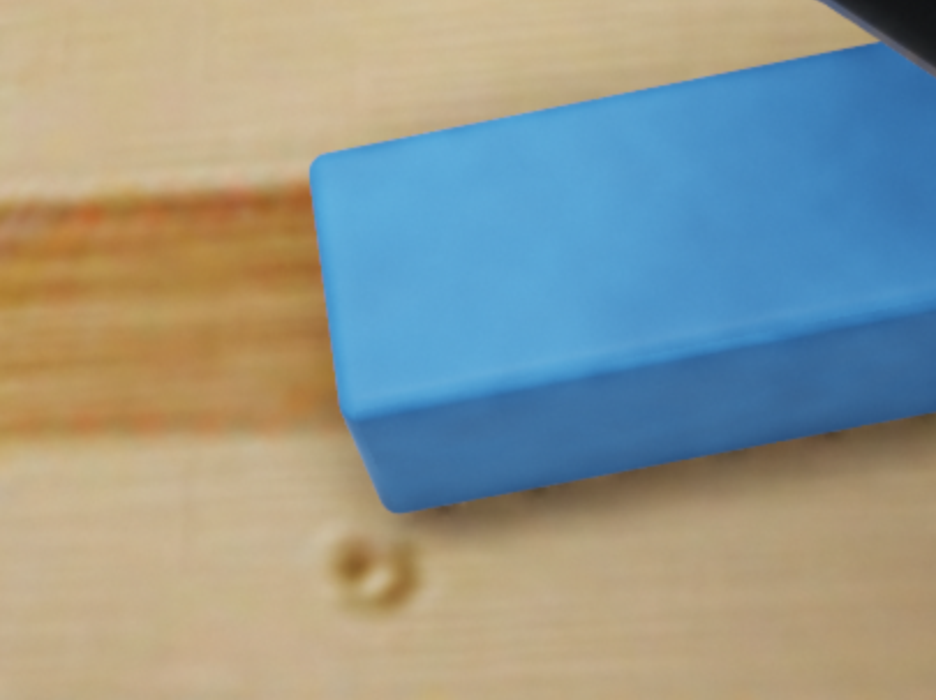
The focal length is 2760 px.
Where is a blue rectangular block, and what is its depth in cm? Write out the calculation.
Pixel: (761, 204)
Endpoints: (629, 92), (699, 457)
Size in pixels = √((699 - 629)² + (457 - 92)²) = 372 px
True size ≈ 3.7 cm
Depth = focal length × true size / size in pixels = 2760 × 3.7 / 372 = 27.5 cm
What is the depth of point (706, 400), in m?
0.267
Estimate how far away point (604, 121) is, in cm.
27.1
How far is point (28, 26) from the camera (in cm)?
32.2
